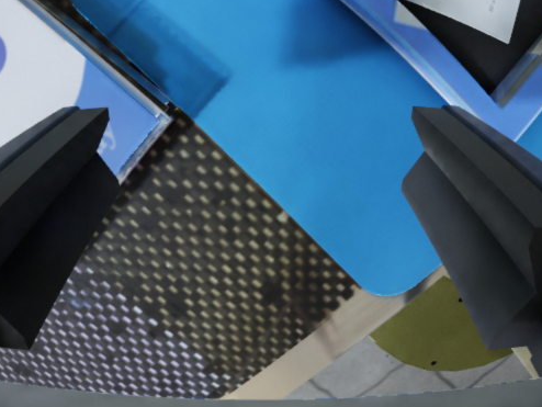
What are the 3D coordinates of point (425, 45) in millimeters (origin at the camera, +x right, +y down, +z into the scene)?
(56, -59, 146)

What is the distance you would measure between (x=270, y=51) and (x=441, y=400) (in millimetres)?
154

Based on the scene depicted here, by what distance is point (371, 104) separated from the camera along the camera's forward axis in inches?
6.66

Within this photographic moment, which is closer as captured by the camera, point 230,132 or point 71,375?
point 230,132

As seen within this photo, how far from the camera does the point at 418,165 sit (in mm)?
99

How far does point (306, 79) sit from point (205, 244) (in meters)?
0.082

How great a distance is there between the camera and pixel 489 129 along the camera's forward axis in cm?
7.8

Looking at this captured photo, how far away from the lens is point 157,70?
6.37 inches

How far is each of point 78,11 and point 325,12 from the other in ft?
0.320

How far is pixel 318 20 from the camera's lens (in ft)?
0.518

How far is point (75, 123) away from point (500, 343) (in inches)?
3.46

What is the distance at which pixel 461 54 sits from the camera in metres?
0.157

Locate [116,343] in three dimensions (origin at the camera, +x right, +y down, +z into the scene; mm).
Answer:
(-79, 71, 205)

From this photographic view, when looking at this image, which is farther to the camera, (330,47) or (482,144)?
(330,47)

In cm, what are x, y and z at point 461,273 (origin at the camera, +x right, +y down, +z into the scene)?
(3.2, 1.2, 6.9)

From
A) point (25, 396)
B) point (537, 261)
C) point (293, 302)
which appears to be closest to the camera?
point (25, 396)

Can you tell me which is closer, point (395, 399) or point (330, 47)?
point (395, 399)

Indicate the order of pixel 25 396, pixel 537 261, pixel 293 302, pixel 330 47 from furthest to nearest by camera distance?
pixel 293 302, pixel 330 47, pixel 537 261, pixel 25 396

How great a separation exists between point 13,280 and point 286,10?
0.452 ft

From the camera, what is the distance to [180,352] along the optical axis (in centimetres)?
20.8

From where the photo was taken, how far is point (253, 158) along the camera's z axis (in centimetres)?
17.5

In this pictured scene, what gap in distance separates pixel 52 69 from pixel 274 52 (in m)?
0.082

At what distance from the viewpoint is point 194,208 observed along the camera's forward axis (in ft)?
0.603
